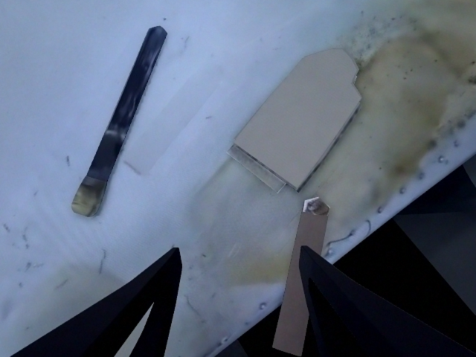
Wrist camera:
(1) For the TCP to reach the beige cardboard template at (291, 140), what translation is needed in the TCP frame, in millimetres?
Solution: right: 52 / up: 29 / forward: 122
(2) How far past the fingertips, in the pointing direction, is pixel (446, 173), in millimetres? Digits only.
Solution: 107
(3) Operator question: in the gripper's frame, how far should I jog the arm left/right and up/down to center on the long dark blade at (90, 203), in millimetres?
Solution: left: 146 / down: 26
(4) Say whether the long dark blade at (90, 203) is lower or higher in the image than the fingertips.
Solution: higher
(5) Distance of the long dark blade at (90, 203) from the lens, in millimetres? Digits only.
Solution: 205
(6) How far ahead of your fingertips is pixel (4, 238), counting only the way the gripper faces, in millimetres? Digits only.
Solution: 82
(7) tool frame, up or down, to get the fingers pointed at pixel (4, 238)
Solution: down
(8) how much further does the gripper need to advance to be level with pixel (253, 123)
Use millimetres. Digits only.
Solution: 135
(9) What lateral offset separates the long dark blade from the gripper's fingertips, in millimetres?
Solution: left: 146
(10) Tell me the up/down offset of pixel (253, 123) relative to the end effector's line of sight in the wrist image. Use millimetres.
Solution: up: 44
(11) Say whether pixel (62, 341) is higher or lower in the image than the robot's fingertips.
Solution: lower
